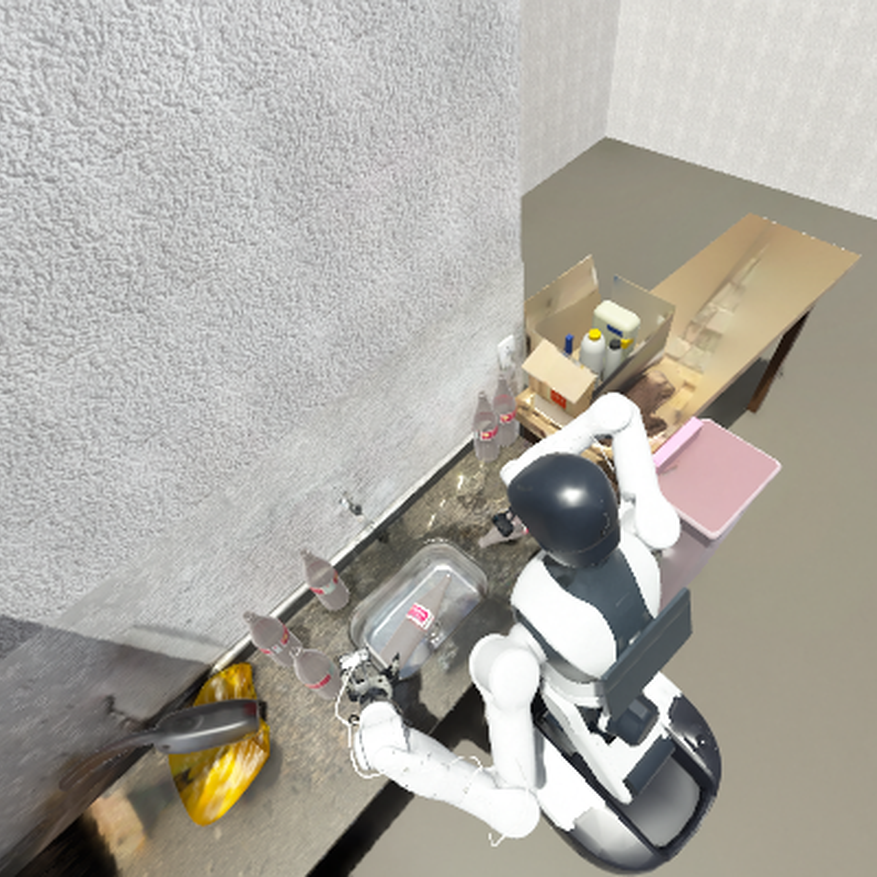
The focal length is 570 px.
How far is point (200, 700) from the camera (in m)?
1.534
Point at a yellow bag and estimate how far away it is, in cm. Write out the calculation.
Location: (229, 766)
Edges: (179, 793), (267, 760)
Size in the image = sqrt((267 - 179)**2 + (793 - 760)**2) = 94 px
True size ~ 22.7 cm
Depth = focal length * true size / size in the image = 570 * 22.7 / 94 = 137.6 cm
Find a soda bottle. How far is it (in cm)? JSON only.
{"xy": [490, 439], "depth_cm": 184.2}
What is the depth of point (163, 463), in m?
1.098
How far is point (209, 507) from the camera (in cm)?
124.4
